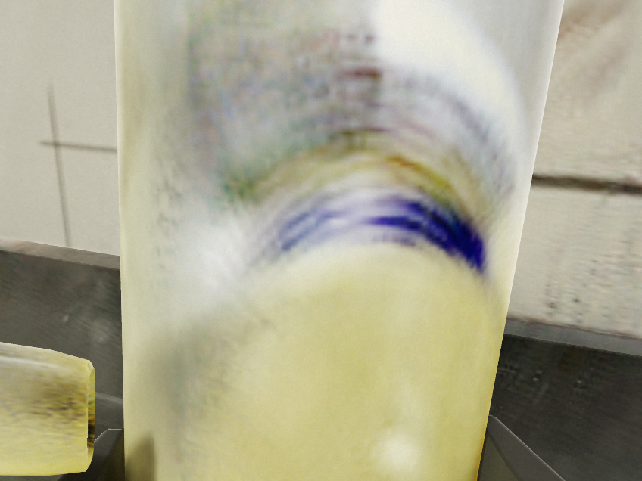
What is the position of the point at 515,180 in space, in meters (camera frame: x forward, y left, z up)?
(0.093, -0.024, 0.007)

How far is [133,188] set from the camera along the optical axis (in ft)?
0.308

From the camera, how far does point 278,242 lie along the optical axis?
0.273ft

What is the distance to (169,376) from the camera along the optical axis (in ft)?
0.310

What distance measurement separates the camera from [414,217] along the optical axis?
84mm

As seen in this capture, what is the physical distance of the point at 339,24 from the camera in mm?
77

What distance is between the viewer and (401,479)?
0.095 m

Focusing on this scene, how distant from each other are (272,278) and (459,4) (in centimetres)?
3.5

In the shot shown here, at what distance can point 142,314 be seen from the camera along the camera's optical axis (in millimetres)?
97

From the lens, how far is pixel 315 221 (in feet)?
0.270

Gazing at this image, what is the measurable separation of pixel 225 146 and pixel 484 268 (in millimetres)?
35

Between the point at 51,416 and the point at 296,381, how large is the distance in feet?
0.091

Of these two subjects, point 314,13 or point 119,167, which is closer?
point 314,13

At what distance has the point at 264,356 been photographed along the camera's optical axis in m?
0.087

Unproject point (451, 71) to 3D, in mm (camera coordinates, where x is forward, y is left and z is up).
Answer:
(81, -14, 18)

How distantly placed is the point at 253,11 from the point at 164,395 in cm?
4.9

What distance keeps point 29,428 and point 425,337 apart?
0.046 metres

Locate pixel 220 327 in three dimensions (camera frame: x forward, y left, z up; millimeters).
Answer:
(88, 12, -10)
